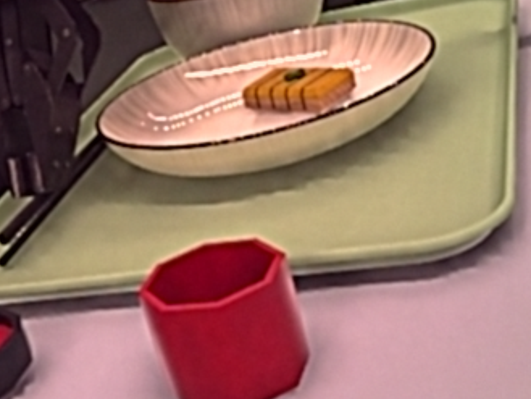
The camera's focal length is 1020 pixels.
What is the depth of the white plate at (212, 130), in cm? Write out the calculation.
Physical size ~ 17.3 cm
Edges: (106, 142), (432, 60)
Size in pixels = sqrt((432 - 106)**2 + (142 - 60)**2) = 336 px
Distance from the camera = focal length * physical size / size in pixels = 1020 * 17.3 / 336 = 52.5 cm
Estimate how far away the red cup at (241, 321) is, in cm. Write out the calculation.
Physical size ~ 5.0 cm
Edges: (155, 348), (298, 305)
Size in pixels = sqrt((298 - 155)**2 + (348 - 305)**2) = 149 px
Distance from the camera = focal length * physical size / size in pixels = 1020 * 5.0 / 149 = 34.2 cm
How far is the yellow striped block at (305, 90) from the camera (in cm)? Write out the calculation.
Physical size ~ 6.0 cm
Edges: (244, 90), (353, 90)
Size in pixels = 353 - 244 = 109 px
Distance from the camera = focal length * physical size / size in pixels = 1020 * 6.0 / 109 = 56.1 cm
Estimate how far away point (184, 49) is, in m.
0.658
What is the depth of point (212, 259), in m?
0.361
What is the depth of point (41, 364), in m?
0.404
